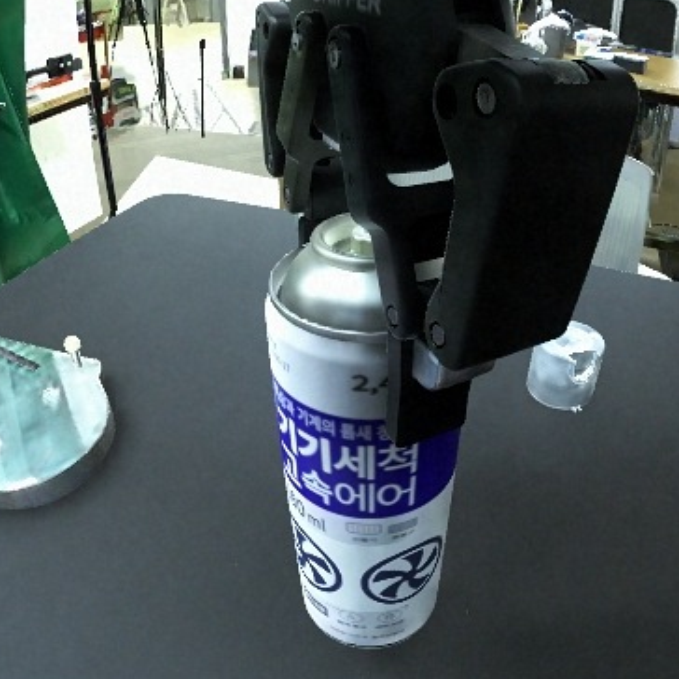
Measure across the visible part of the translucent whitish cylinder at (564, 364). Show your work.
Actual size ≈ 7.4 cm
Endpoints: (553, 408), (576, 323)
Apparent size = √((576 - 553)² + (408 - 323)²) = 88 px
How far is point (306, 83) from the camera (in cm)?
14.7
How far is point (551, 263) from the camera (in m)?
0.10
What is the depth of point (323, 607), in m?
0.21
